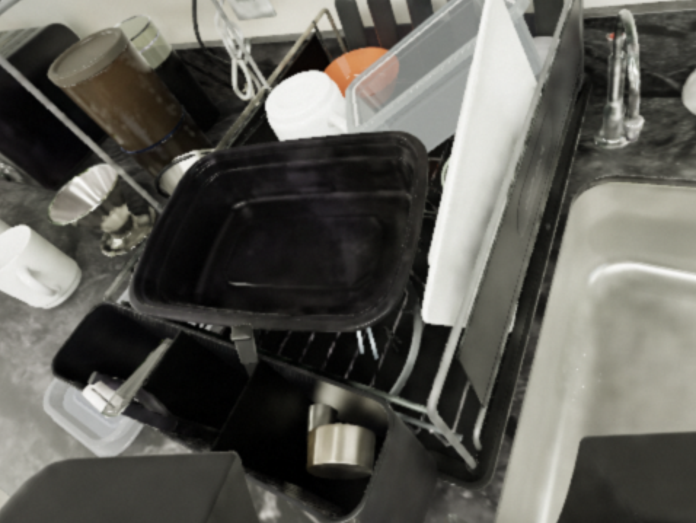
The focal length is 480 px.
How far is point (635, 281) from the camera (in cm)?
55.1
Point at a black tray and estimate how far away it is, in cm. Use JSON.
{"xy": [226, 239], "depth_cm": 41.3}
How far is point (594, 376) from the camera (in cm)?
50.6
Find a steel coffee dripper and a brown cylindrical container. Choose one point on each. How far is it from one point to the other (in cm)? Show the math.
Steel coffee dripper: at (88, 204), depth ≈ 66.1 cm
Brown cylindrical container: at (141, 124), depth ≈ 61.2 cm
Gap across the image ≈ 14.2 cm
Depth gap = 66.1 - 61.2 = 4.9 cm
Total distance = sqrt(gap across the image^2 + depth gap^2) = sqrt(14.2^2 + 4.9^2) = 15.0 cm
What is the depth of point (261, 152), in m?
0.39
